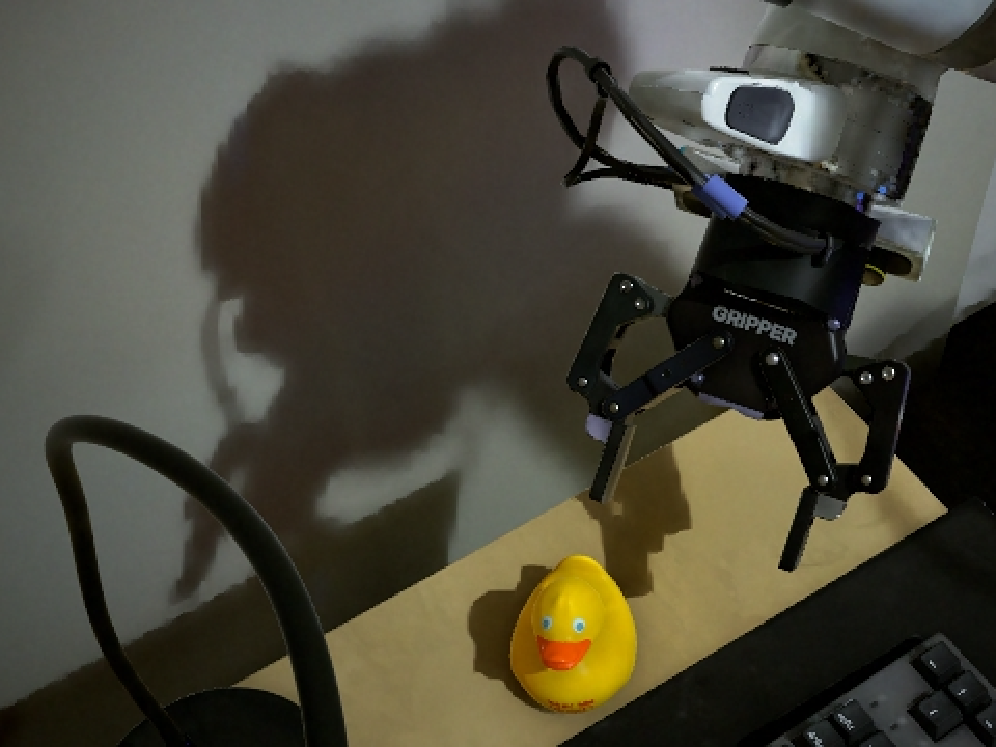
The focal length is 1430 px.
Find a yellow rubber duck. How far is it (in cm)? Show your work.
Pixel: (538, 640)
Opposite edges: (525, 690), (622, 593)
Span in pixels = sqrt((622 - 525)^2 + (690 - 593)^2) = 137 px
True span ≈ 6.9 cm
Distance from the camera = focal length * true span / span in pixels = 1430 * 6.9 / 137 = 72.0 cm
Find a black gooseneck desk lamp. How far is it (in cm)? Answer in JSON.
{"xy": [260, 718], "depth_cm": 69.2}
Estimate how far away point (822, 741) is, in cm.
66.4
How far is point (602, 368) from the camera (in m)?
0.677
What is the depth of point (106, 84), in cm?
84.3
